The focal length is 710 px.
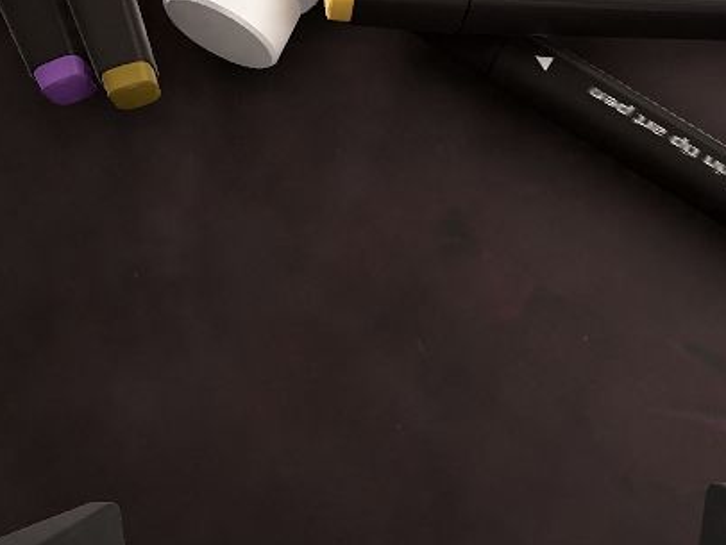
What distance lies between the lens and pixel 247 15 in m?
0.16

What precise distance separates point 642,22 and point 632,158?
31 mm

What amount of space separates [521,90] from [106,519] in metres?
0.14

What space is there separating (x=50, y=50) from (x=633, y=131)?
0.13 m

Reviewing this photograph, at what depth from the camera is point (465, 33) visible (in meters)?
0.16

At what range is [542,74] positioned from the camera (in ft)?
0.55

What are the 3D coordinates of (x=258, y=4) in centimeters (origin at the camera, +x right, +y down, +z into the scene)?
(-2.3, -5.9, 15.8)

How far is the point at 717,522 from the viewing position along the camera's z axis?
0.07m

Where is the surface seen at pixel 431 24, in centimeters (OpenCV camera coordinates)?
(1.5, -5.6, 15.8)

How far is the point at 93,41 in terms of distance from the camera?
0.509ft

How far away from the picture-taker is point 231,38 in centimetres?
16.7

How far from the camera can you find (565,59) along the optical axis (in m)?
0.17

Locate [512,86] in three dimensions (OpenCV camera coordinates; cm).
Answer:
(3.7, -4.5, 17.2)

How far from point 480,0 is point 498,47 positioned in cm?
1.8

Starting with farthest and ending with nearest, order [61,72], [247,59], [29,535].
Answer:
[247,59] → [61,72] → [29,535]

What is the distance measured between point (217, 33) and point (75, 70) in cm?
3.3

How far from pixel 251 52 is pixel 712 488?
5.50 inches

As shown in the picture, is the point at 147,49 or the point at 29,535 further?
the point at 147,49

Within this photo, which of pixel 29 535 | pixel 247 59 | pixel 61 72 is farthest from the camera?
pixel 247 59

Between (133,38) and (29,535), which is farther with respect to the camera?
(133,38)

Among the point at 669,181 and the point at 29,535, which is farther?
the point at 669,181

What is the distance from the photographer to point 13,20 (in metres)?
0.16

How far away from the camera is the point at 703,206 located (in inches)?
6.65
